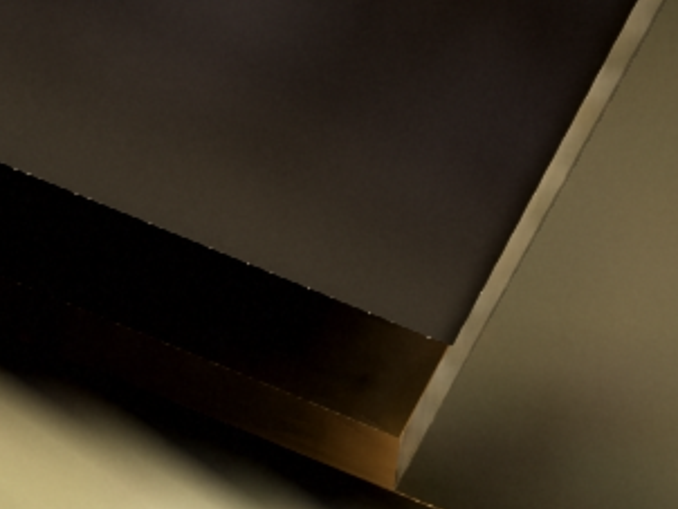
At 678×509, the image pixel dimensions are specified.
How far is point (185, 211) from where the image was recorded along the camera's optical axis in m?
0.63

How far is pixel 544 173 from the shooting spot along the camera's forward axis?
572 mm

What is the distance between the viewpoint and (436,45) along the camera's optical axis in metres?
0.54

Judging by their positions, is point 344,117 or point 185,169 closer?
point 344,117

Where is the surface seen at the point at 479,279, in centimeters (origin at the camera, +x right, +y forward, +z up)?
(10.2, 61.7, -1.7)

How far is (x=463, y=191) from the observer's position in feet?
1.93

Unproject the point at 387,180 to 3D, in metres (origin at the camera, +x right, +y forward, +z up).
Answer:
(0.034, 0.593, 0.053)

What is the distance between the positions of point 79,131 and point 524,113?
1.046 ft

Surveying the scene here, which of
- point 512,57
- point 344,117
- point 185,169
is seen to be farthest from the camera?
point 185,169

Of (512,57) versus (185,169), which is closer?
(512,57)

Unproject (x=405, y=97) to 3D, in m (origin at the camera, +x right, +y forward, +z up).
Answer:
(0.044, 0.562, 0.106)

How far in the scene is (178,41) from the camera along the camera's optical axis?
0.57 m

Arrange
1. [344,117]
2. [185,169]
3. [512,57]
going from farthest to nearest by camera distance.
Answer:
1. [185,169]
2. [344,117]
3. [512,57]

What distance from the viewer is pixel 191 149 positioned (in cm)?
60.6

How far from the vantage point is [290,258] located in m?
0.64

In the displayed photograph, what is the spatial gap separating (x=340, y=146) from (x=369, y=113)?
0.03 m

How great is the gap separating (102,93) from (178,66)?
0.06 m

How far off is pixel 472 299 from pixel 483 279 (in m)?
0.02

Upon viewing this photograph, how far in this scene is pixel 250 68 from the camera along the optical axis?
0.57m

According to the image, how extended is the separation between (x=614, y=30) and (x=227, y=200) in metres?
0.29

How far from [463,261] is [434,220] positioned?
0.04 meters

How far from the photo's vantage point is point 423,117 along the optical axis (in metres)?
0.57
